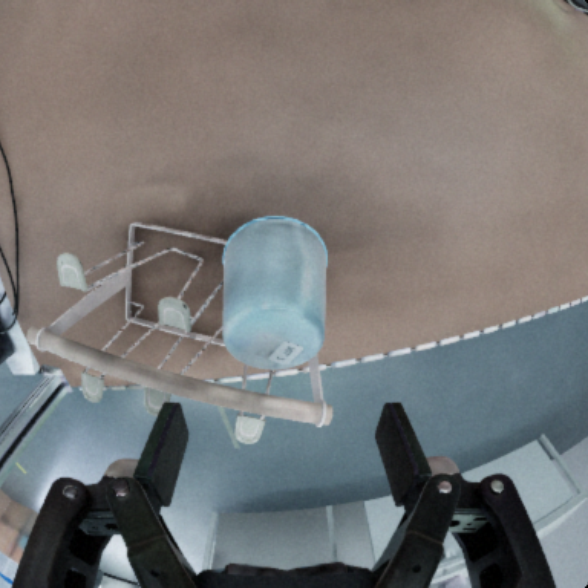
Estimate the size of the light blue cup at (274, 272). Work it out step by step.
Real span: about 11.6 cm
Endpoints: (274, 216), (274, 369)
Apparent span = 369 - 216 = 153 px
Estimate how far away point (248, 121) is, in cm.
27.0
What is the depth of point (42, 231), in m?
0.312
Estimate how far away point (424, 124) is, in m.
0.263
